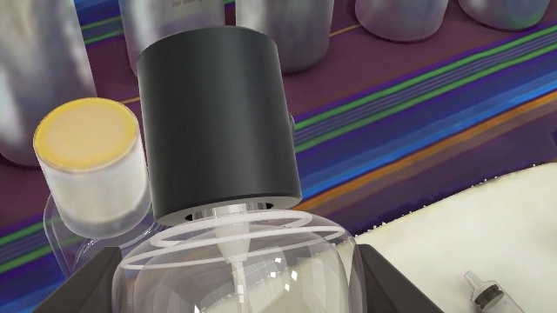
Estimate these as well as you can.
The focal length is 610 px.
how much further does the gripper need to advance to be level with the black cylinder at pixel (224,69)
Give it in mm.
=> Still 10 mm.
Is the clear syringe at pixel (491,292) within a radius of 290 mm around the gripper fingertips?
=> Yes
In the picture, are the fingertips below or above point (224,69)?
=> In the picture, the fingertips are below point (224,69).
